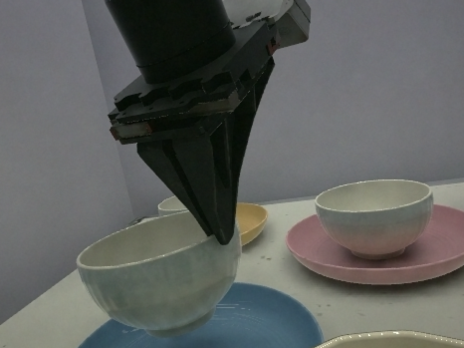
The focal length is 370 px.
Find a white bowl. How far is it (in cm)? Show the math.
Position in the image: (190, 271)
Endpoints: (91, 299), (240, 254)
Size in pixels = sqrt((240 - 91)^2 + (299 - 254)^2) = 156 px
Real size ≈ 9.9 cm
Distance = focal length * real size / size in pixels = 370 * 9.9 / 156 = 23.5 cm
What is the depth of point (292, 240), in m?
0.451
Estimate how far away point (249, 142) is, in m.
0.730
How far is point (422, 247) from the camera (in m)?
0.398
